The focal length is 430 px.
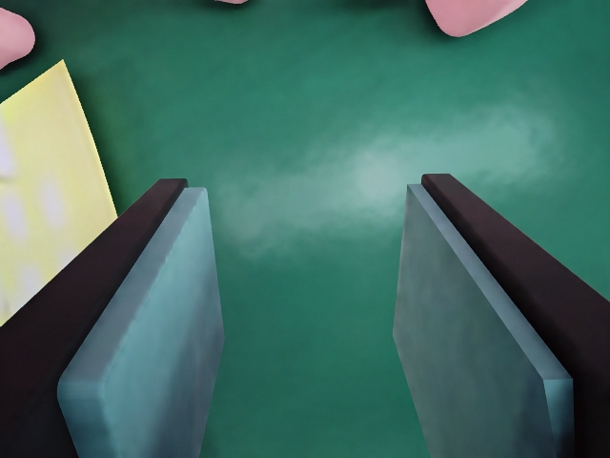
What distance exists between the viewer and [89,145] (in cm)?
14.1

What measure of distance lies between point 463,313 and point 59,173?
145 millimetres

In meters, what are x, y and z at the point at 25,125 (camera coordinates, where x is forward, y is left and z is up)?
(0.144, 0.094, 0.035)

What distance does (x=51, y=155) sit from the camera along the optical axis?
0.472 ft

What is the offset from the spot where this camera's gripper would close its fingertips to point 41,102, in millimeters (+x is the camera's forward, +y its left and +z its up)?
(72, 87, 48)

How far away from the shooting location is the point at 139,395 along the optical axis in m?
0.04

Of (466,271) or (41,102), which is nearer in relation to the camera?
(466,271)

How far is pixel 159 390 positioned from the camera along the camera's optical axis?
4.0cm

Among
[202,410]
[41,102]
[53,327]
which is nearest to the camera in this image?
[53,327]

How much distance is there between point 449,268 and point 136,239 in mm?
33

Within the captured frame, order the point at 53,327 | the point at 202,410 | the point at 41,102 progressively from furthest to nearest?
the point at 41,102, the point at 202,410, the point at 53,327

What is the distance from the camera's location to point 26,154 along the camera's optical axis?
0.15m

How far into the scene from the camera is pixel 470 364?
0.04 meters

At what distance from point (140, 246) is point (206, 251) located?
17 mm

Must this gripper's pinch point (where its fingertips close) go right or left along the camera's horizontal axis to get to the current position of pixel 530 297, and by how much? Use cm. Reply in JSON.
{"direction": "right", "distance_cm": 1.8}

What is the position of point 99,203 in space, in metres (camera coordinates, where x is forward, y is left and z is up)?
(0.145, 0.070, 0.009)

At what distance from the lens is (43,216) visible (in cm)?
14.8

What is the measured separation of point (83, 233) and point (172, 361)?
0.399 feet

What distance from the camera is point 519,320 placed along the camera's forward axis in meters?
0.03

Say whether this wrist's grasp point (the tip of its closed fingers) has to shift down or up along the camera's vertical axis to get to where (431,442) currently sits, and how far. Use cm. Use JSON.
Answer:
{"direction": "down", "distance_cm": 2.1}

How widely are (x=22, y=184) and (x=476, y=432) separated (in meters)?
0.16

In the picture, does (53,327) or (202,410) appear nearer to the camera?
(53,327)

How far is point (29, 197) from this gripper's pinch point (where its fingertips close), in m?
0.12

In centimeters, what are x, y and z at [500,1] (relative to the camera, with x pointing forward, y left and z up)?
(11.5, -5.3, 6.1)

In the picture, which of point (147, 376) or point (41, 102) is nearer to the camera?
point (147, 376)

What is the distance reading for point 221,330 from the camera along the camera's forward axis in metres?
0.07
